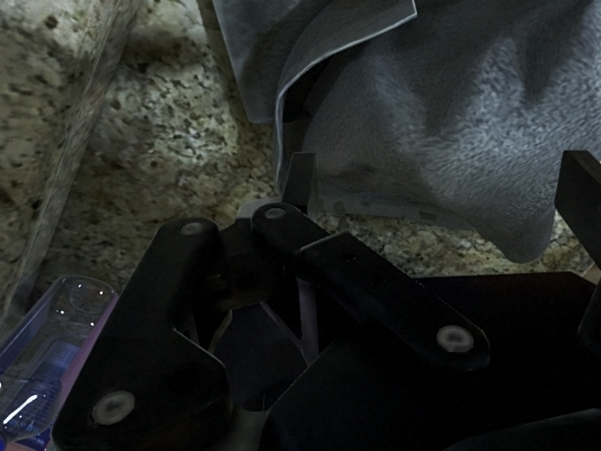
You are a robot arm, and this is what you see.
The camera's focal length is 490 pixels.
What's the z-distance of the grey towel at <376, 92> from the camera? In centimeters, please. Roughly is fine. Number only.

27

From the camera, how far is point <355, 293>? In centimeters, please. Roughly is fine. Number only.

9

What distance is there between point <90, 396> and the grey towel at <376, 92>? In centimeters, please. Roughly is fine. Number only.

23

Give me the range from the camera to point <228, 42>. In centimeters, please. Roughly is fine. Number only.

36

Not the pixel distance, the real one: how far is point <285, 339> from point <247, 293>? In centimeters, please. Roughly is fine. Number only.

32

